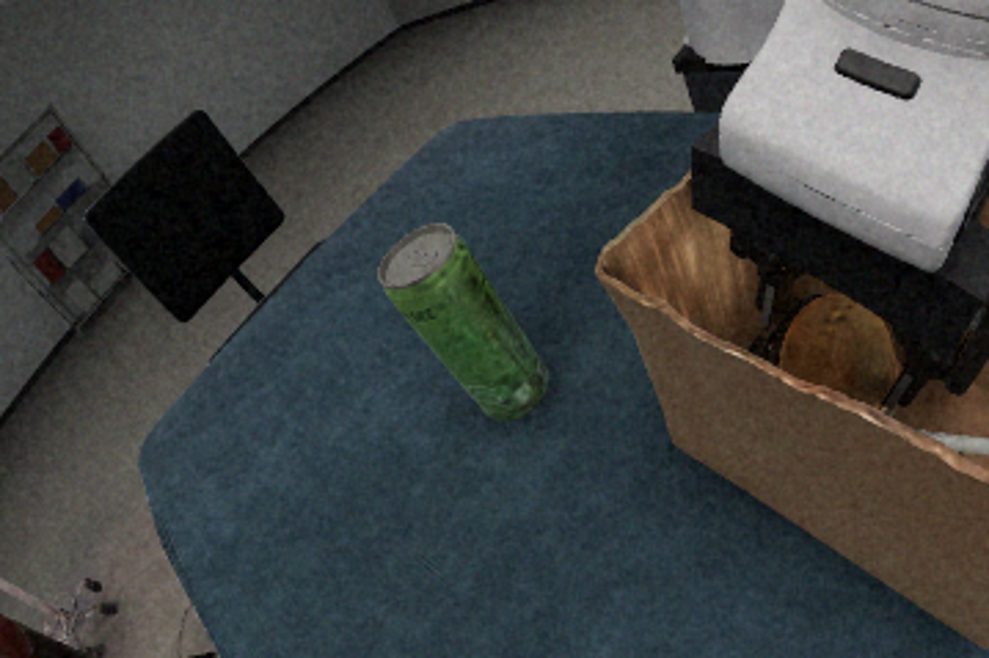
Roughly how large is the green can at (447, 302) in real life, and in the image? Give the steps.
True span ≈ 14.8 cm
Endpoints: (404, 237), (523, 415)
Span in pixels = √((523 − 404)² + (415 − 237)²) = 214 px
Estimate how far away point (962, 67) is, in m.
0.085
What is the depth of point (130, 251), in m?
1.171
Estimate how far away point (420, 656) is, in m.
0.274
